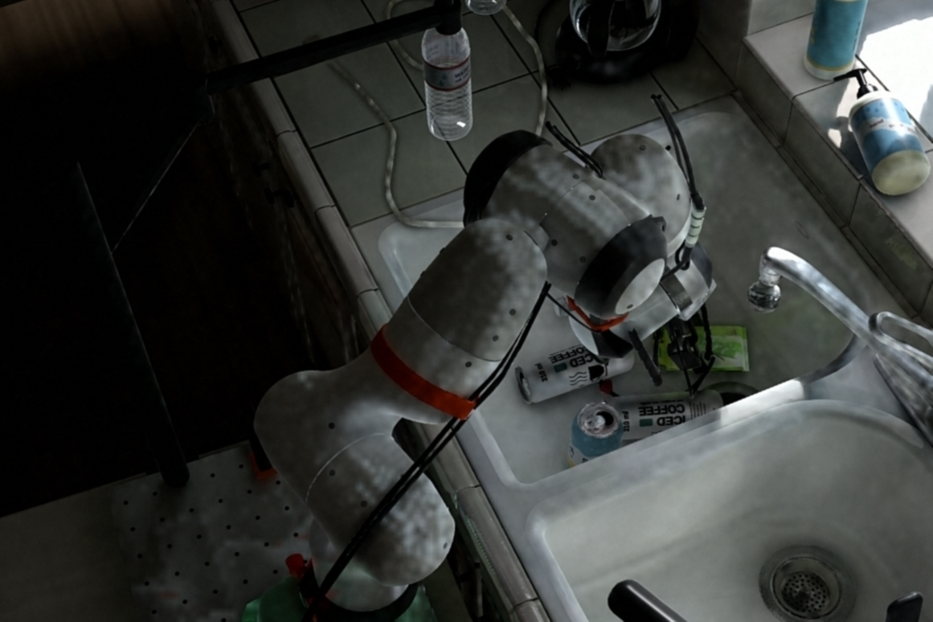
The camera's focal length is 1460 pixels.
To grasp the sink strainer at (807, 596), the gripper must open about 0.08 m.
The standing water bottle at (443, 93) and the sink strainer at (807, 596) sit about 0.78 m from each other.
